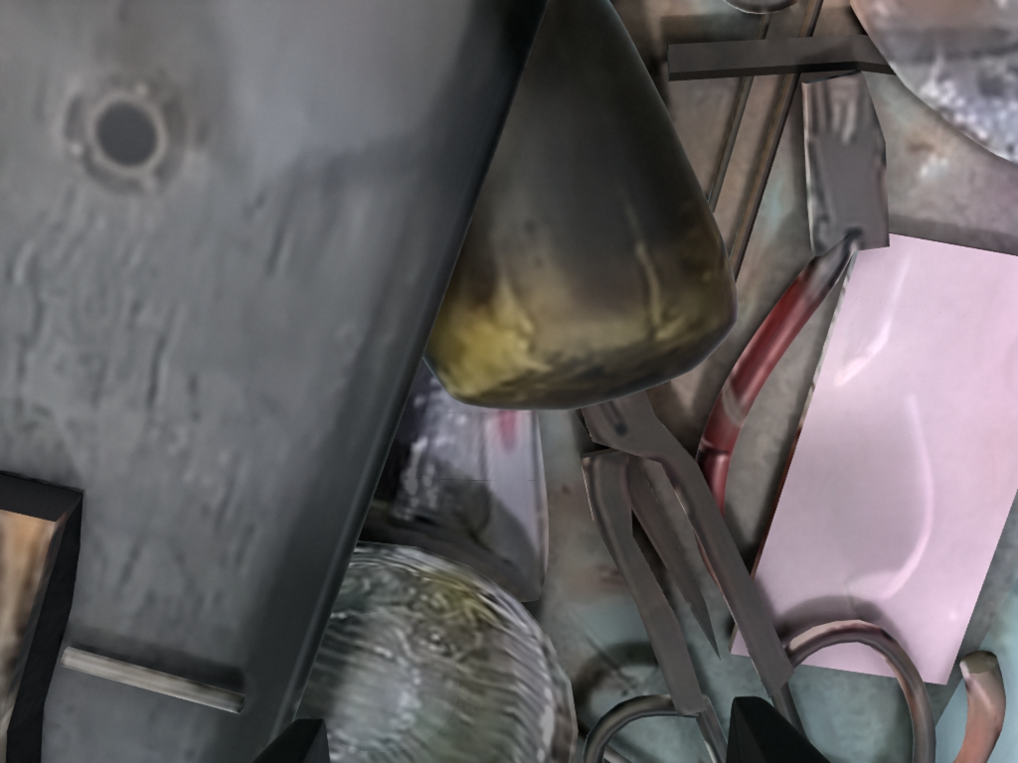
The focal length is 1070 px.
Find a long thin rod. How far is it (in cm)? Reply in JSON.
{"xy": [740, 243], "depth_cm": 23.7}
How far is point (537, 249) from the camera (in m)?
0.181
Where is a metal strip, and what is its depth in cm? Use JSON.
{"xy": [725, 57], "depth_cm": 22.3}
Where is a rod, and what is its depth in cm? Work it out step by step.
Location: (210, 696)
Endpoints: (61, 655), (244, 705)
Apparent span = sqrt((244 - 61)**2 + (705 - 655)**2) = 190 px
True span ~ 2.9 cm
Distance from the camera = focal length * true span / apparent span = 1070 * 2.9 / 190 = 16.3 cm
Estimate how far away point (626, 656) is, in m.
0.271
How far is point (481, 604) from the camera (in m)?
0.250
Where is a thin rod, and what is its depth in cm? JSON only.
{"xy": [717, 190], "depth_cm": 23.4}
